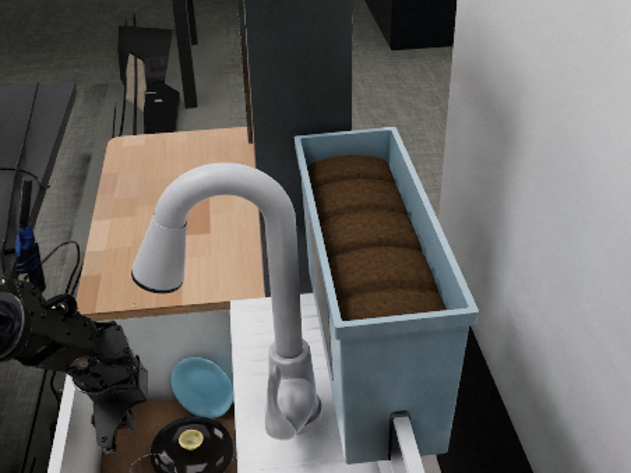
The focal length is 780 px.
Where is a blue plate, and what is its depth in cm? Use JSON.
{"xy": [203, 389], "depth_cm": 86.5}
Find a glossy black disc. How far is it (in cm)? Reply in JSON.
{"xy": [193, 452], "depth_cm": 80.3}
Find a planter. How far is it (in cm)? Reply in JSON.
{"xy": [388, 222], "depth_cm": 60.8}
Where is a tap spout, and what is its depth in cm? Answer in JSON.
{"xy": [172, 205], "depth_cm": 54.1}
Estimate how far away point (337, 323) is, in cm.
49.2
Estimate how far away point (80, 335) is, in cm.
57.8
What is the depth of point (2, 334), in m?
0.52
